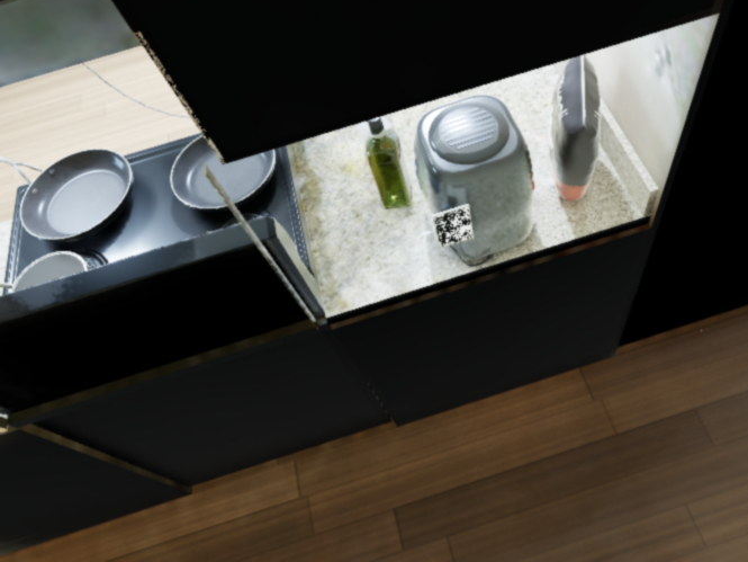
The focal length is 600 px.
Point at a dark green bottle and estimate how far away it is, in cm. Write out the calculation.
Pixel: (378, 151)
Edges: (371, 172), (405, 163)
Size in pixels = sqrt((405 - 371)^2 + (172 - 163)^2) = 35 px
Real size: about 8.7 cm
Depth = focal length * real size / size in pixels = 600 * 8.7 / 35 = 149.1 cm
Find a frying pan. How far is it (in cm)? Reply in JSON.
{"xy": [101, 187], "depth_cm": 163.7}
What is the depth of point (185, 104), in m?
0.811
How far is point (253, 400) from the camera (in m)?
1.698
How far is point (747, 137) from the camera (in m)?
1.302
